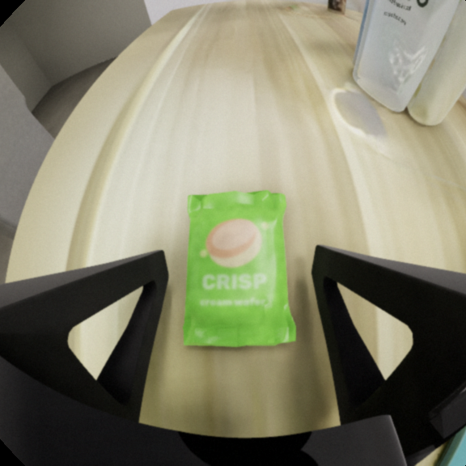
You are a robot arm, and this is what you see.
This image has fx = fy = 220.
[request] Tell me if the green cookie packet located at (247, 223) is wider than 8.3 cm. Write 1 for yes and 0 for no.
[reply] 0
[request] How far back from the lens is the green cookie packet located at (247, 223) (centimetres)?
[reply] The distance from the camera to the green cookie packet located at (247, 223) is 9.9 cm.
